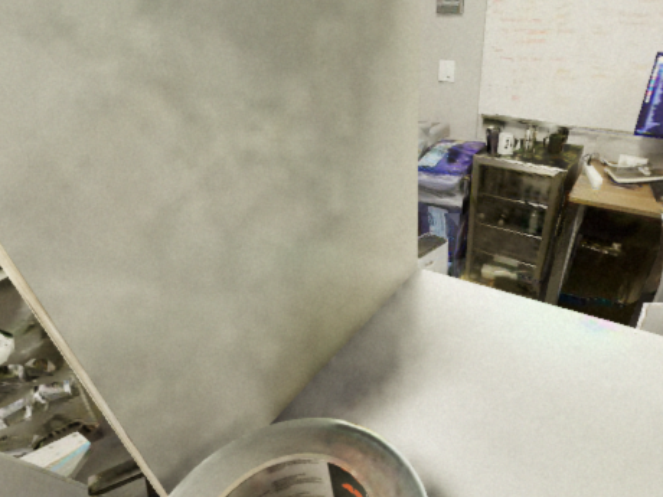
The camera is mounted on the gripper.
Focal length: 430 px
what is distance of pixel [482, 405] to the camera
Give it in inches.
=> Close to 10.9 in.
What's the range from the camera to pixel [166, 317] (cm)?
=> It's 21.3 cm away.
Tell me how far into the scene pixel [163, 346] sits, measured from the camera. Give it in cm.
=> 21.5 cm, roughly.
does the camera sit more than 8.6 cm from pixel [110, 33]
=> yes
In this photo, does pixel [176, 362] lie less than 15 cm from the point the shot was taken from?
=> no
